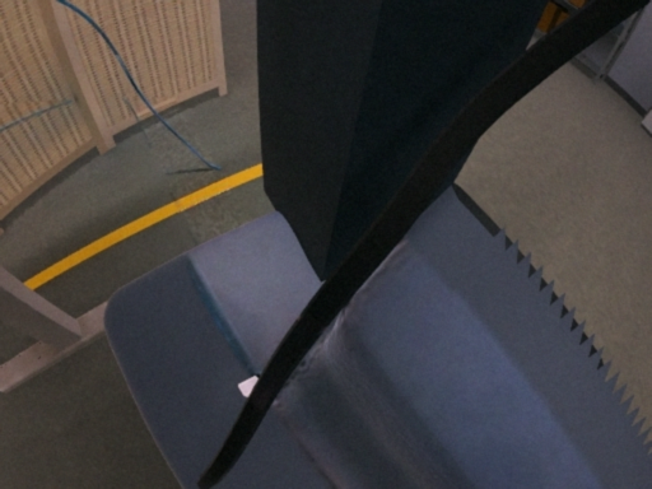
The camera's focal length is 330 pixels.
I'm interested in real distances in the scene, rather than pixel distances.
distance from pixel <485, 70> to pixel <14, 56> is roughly 104.1 cm
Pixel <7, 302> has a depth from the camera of 38.5 cm.
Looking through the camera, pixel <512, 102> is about 12.1 cm away.
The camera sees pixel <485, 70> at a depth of 17.4 cm.
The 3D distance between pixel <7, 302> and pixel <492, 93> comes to 71.8 cm.
